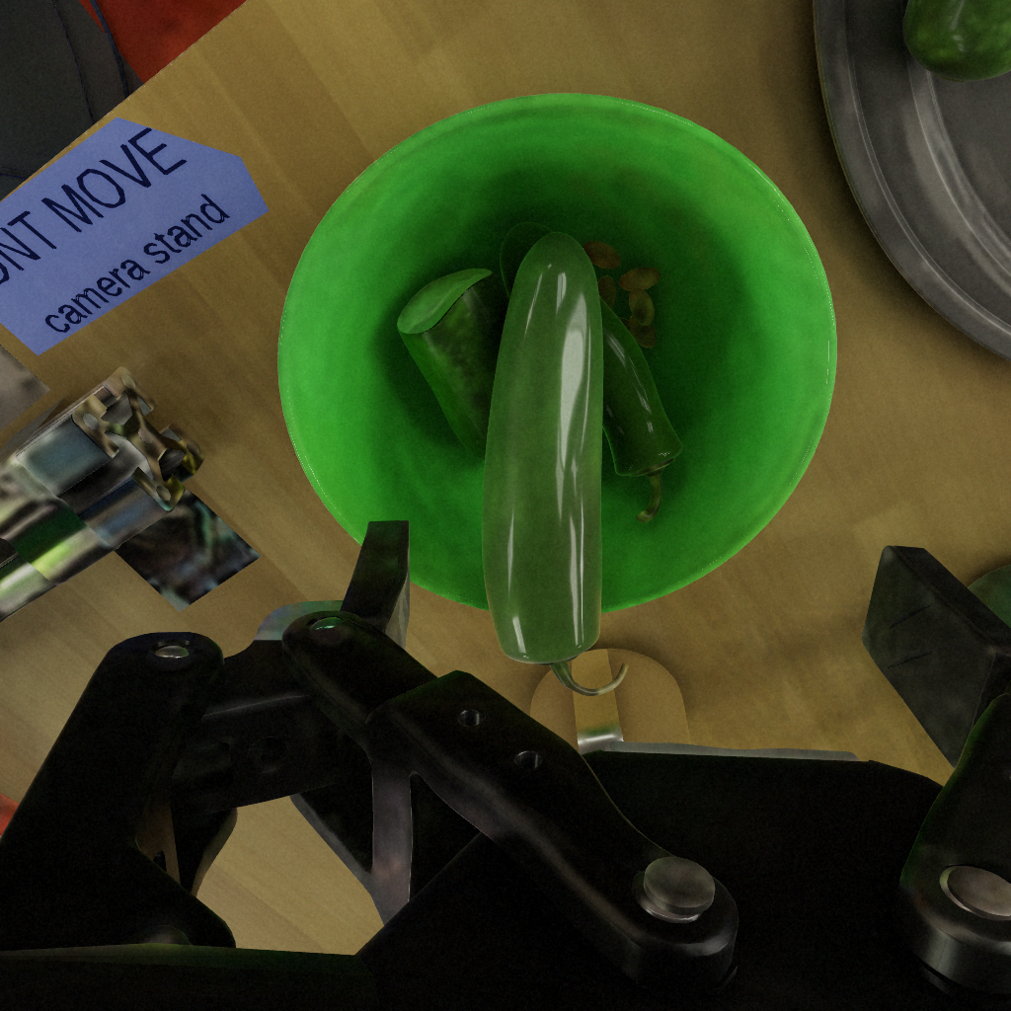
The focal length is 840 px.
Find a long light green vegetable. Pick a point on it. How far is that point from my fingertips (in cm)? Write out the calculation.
Where the fingertips would meet: pixel (633, 547), depth ≈ 16.9 cm
Long light green vegetable: pixel (524, 591), depth ≈ 24.4 cm
Forward = object depth - fingertip depth = 24.4 - 16.9 = 7.5 cm
Right of the fingertips ≈ -2.0 cm
Down from the fingertips ≈ 1.7 cm
Straight-line distance = √(forward² + right² + down²) = √(7.5² + (-2.0)² + 1.7²) = 7.9 cm
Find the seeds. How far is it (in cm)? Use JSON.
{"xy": [636, 323], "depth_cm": 29.5}
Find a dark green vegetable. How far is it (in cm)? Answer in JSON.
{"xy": [638, 446], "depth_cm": 27.5}
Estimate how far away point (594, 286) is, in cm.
24.4
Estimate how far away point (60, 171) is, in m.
0.273
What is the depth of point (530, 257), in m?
0.243
